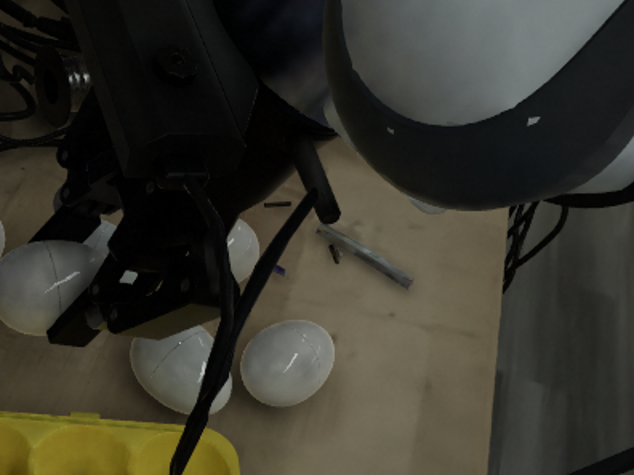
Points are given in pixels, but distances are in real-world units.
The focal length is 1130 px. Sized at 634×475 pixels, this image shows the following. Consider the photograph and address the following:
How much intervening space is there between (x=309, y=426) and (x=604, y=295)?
1.869 m

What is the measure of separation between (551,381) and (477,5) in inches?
76.16

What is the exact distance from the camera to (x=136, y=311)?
48.2 cm

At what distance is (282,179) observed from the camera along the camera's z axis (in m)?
0.475

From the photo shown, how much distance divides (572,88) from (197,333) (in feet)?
1.157

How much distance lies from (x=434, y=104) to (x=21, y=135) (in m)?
0.523

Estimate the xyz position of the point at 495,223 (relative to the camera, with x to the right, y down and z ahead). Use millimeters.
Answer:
(129, -10, 826)

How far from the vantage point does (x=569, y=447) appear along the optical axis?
2.020 m

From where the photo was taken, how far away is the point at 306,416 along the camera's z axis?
632 mm

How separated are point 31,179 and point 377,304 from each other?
0.774 ft

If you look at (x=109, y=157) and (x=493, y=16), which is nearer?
(x=493, y=16)

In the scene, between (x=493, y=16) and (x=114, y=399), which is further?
(x=114, y=399)

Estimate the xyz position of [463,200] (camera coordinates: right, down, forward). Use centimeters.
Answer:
(3.9, -1.0, 30.8)

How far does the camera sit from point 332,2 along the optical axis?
0.309 m

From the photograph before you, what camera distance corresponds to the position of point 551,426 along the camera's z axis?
204.9cm

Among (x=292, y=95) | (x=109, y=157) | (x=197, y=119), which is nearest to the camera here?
(x=197, y=119)

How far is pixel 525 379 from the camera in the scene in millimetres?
2126

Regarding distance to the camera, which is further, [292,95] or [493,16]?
[292,95]

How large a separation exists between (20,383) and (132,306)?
14.4 centimetres

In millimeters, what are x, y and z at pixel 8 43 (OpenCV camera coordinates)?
(-227, -143, 836)

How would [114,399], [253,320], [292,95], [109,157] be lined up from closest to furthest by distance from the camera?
[292,95], [109,157], [114,399], [253,320]

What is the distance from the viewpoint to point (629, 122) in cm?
28.8

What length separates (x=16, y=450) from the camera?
20.96 inches
